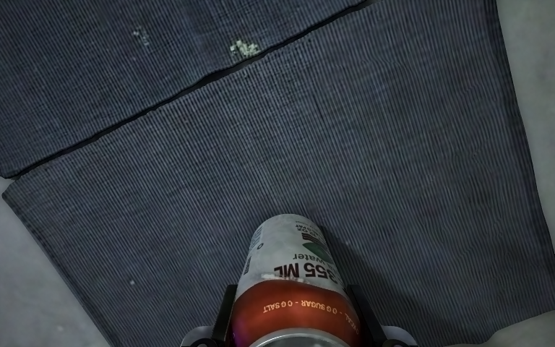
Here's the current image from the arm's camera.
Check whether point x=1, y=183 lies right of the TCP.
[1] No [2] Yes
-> 1
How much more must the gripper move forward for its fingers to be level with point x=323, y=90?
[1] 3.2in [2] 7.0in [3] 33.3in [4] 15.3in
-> 1
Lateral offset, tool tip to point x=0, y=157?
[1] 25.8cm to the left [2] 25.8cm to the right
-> 1
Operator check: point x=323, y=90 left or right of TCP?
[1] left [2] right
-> 2
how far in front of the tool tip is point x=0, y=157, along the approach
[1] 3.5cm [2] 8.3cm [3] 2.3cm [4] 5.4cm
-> 2
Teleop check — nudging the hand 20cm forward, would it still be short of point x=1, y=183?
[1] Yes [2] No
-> 2
